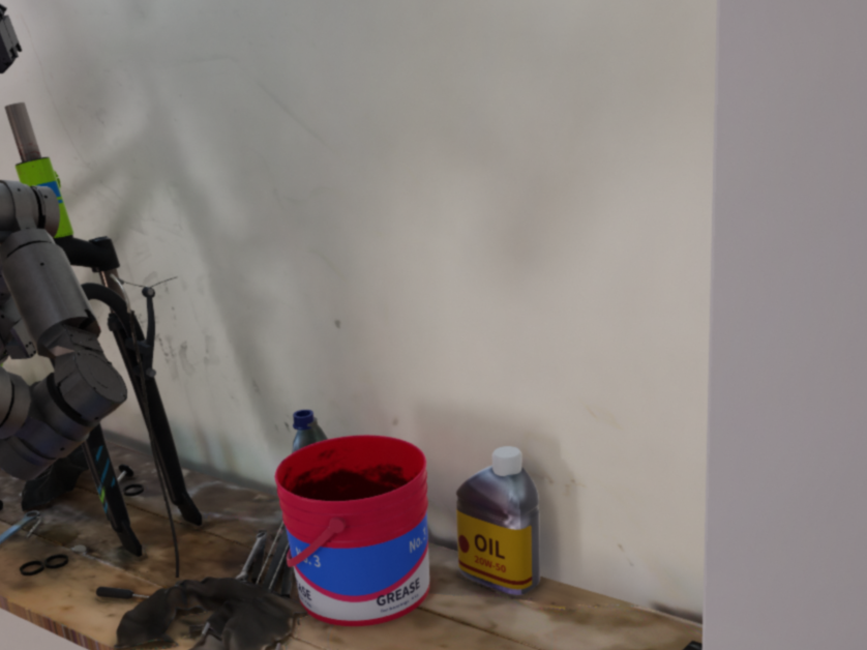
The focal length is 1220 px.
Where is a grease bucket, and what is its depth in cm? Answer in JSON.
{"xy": [374, 516], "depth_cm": 154.0}
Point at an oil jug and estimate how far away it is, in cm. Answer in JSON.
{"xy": [504, 514], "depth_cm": 160.7}
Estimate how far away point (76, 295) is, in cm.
133.0
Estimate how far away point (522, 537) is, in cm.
161.1
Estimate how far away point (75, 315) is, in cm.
131.1
